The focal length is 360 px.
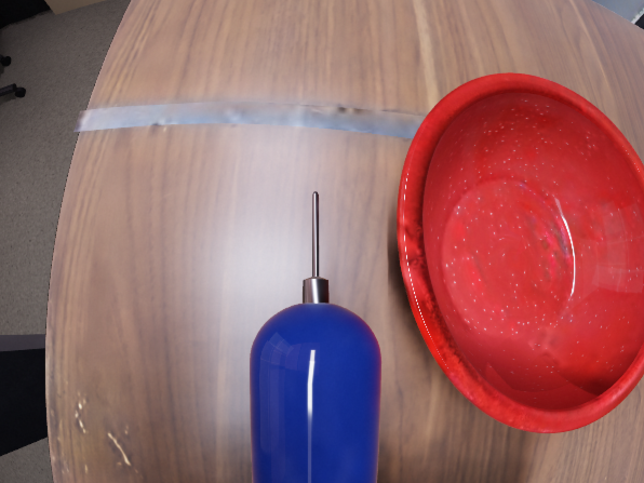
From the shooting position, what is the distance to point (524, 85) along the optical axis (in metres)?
0.139

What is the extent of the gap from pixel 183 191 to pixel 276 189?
50 millimetres

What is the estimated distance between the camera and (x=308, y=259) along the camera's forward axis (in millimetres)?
173

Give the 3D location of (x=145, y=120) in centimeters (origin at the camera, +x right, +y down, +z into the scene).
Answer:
(-10.3, -7.3, 18.5)

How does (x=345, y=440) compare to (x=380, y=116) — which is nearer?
(x=345, y=440)

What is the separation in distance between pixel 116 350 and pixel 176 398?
4.1cm

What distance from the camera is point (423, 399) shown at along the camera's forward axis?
0.528 feet

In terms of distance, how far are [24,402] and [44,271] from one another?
89.8 cm

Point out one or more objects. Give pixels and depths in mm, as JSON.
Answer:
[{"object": "blue air pump", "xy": [300, 429], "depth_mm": 73}, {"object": "red bowl", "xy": [549, 298], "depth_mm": 172}]

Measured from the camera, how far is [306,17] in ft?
0.675

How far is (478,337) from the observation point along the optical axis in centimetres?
16.1

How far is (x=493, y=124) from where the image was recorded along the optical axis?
0.162 m

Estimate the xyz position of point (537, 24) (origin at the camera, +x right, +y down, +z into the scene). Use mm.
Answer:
(180, -182, 221)

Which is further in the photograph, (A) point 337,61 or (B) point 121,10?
(B) point 121,10

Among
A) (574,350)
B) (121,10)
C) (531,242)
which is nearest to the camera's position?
(574,350)

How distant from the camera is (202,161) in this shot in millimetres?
181

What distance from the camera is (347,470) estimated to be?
7.3 cm

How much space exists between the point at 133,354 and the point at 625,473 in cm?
33.7
